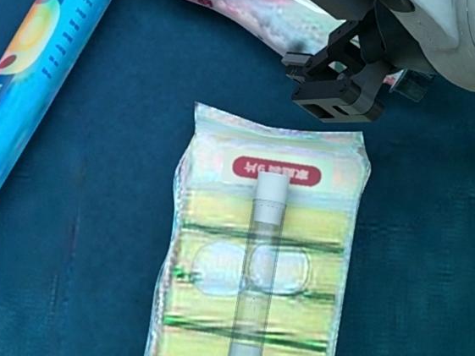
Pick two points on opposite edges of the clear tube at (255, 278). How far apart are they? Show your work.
Actual size ≈ 2.0 cm
Edge pixels: (240, 276), (274, 282)
Apparent size = √((274 − 240)² + (282 − 276)²) = 35 px
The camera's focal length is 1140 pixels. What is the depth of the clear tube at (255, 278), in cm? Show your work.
Distance = focal length × actual size ÷ apparent size = 1140 × 2.0 ÷ 35 = 65.1 cm
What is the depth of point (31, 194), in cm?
79.7
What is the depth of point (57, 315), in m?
0.783
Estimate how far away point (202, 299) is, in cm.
70.4
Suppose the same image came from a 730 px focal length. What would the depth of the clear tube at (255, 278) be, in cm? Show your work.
Distance = focal length × actual size ÷ apparent size = 730 × 2.0 ÷ 35 = 41.7 cm
